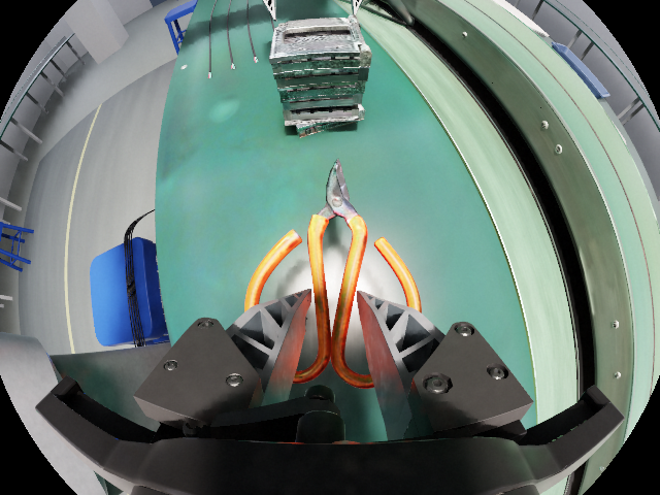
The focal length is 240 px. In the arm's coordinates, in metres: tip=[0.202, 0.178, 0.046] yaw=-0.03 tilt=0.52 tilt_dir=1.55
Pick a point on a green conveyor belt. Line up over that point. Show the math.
Green conveyor belt: pixel (520, 56)
Where the gripper would land: (333, 298)
Offset right in the picture ≈ 0.243 m
Offset up in the picture ≈ 0.291 m
Picture right, in the arm's axes = (cos(yaw), sin(yaw)) = (cos(-0.03), sin(-0.03)) = (1.000, -0.030)
Picture up, in the arm's axes = (-sin(yaw), cos(yaw)) = (0.030, 1.000)
Move = offset right · picture right + offset up · picture up = 0.243 · (1.000, -0.030) + 0.291 · (0.030, 1.000) = (0.252, 0.284) m
New position = tip + move = (0.202, 0.178) + (0.252, 0.284) = (0.454, 0.462) m
Distance to move = √(0.252² + 0.284²) = 0.380 m
Lined up to begin with (within 0.02 m)? 0.380 ≥ 0.02, so no
